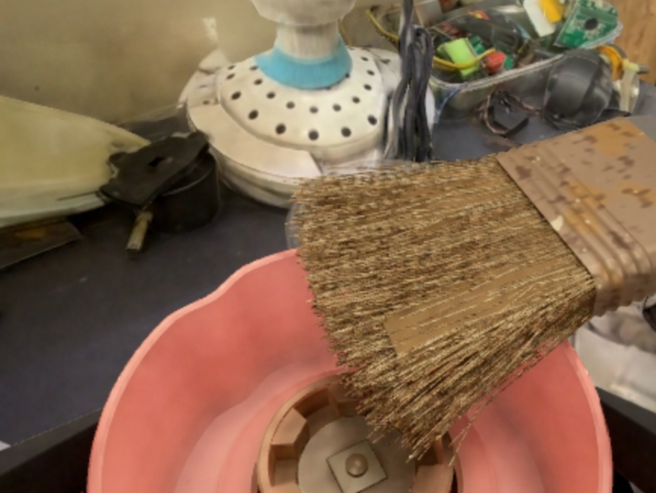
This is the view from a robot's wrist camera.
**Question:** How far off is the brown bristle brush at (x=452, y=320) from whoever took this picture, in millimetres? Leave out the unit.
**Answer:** 98

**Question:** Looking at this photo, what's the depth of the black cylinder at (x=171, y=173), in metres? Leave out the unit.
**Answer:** 0.355

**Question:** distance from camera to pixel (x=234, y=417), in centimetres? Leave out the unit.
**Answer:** 14.2

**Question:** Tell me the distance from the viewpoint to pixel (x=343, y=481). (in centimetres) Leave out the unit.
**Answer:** 11.5

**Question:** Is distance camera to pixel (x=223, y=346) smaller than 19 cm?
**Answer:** yes

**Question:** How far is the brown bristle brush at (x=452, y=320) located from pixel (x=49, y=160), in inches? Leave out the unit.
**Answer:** 13.4

